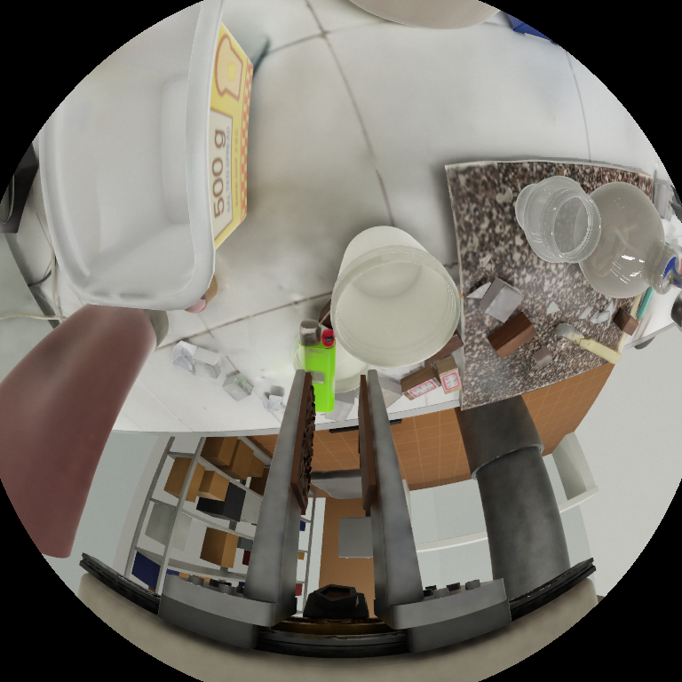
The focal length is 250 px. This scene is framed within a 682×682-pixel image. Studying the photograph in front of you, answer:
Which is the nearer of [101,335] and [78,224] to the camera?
[78,224]

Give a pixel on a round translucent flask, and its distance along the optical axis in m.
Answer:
[617, 277], 0.077 m

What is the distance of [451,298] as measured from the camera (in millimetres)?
103

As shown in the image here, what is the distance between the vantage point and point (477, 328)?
0.16 metres

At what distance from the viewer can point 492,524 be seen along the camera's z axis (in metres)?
0.29

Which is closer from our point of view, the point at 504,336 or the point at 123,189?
the point at 123,189

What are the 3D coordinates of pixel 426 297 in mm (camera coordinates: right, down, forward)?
(48, -24, 134)

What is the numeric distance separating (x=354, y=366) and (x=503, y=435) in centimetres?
34.5

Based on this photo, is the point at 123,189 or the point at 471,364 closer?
the point at 123,189

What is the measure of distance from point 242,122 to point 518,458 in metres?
0.52

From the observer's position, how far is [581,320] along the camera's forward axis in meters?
0.14

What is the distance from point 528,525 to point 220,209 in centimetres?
49.0

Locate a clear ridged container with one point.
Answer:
(564, 226)

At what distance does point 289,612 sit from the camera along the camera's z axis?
0.131 feet

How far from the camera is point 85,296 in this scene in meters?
0.07

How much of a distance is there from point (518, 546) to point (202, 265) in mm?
475

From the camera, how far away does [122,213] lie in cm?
9.0

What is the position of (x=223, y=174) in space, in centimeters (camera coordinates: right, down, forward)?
(-4.7, -6.7, 7.9)

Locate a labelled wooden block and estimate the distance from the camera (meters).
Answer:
(452, 374), 0.185 meters

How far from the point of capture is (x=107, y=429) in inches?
4.25

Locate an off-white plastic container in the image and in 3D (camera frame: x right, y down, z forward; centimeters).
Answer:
(413, 316), at (4.1, -1.4, 13.8)
